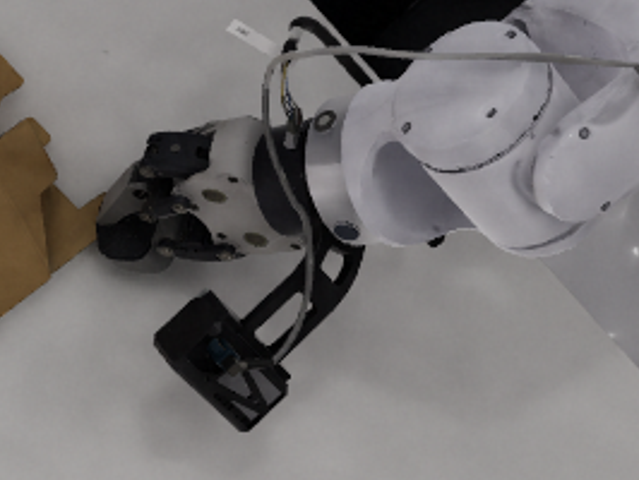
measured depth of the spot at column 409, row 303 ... 5 feet
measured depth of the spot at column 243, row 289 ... 4 feet
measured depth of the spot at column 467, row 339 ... 5 feet
